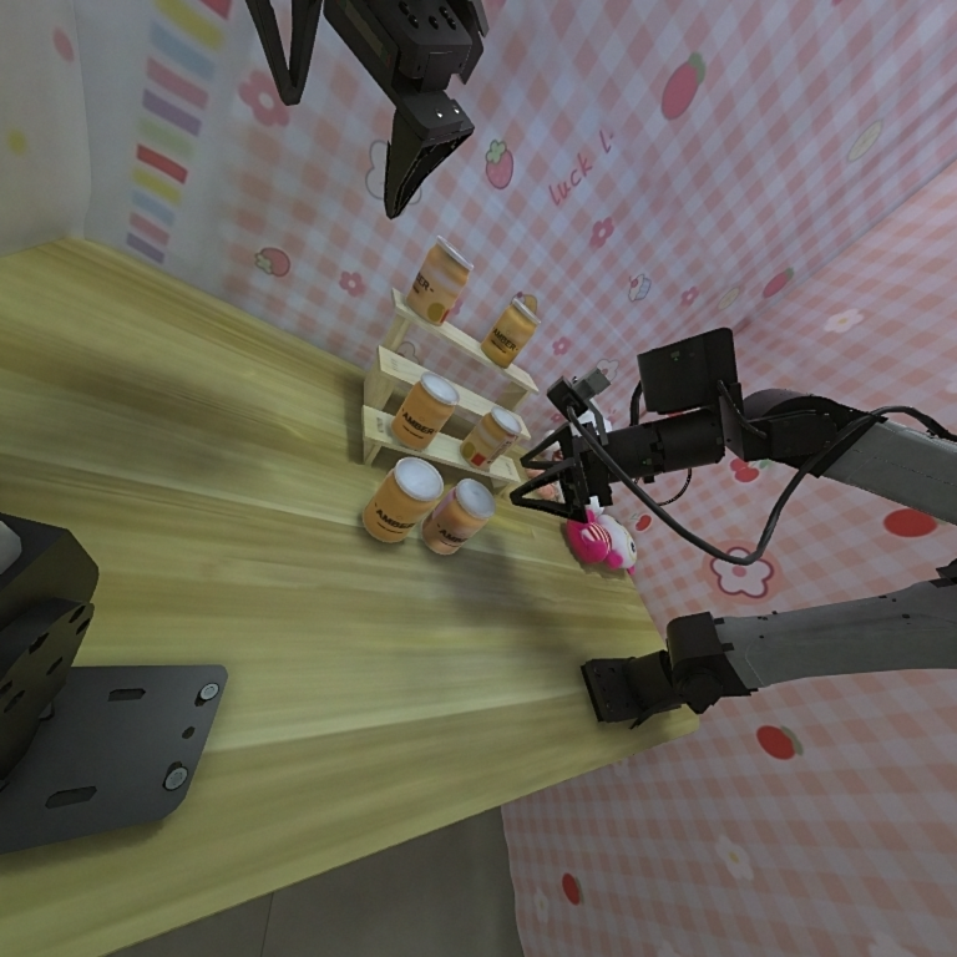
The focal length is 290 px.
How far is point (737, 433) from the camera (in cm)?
26.2
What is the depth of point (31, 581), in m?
0.09
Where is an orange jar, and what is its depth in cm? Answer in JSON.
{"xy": [480, 455], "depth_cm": 47.8}
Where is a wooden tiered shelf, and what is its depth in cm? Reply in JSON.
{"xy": [378, 381], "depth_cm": 46.3}
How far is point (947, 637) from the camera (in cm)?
25.3
